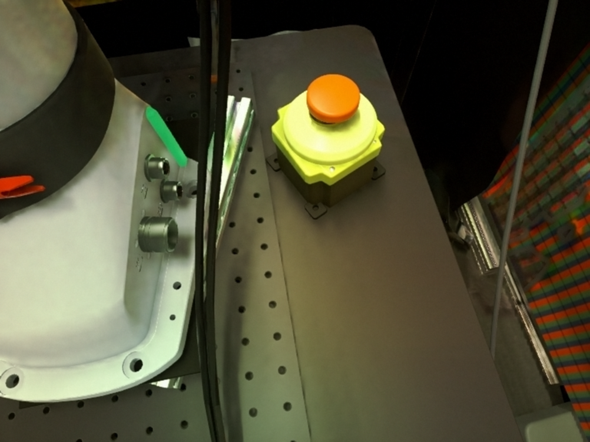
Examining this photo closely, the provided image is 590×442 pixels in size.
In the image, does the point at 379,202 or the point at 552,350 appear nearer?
the point at 379,202

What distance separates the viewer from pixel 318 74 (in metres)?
0.43

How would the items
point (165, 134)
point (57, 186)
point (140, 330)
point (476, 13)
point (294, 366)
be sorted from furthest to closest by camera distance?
point (476, 13) → point (294, 366) → point (165, 134) → point (140, 330) → point (57, 186)

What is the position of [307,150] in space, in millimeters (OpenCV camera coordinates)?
(10, -55, 306)

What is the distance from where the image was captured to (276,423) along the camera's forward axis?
0.937 feet

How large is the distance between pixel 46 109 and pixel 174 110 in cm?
22.7

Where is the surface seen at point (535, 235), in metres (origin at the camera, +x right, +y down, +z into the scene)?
(0.581, 0.034, 0.959)

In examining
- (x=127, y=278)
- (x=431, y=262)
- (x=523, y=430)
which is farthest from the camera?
(x=523, y=430)

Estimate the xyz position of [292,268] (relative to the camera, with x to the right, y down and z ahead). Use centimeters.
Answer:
(-0.2, 4.2, 34.5)

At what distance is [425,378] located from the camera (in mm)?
307

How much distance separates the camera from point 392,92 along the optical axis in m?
0.42

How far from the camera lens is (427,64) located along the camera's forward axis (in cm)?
106.1

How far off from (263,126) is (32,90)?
0.814 ft

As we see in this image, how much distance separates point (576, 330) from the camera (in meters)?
0.88

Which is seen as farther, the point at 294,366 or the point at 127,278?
the point at 294,366

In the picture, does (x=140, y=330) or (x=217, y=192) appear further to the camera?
(x=140, y=330)

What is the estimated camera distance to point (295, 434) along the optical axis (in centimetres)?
28.2

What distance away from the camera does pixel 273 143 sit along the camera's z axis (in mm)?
398

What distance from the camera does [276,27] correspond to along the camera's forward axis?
160.6cm

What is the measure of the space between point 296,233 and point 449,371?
0.17 metres

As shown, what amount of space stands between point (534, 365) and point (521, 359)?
0.04 meters

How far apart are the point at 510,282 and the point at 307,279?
106.0 cm

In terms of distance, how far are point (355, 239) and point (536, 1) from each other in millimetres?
658
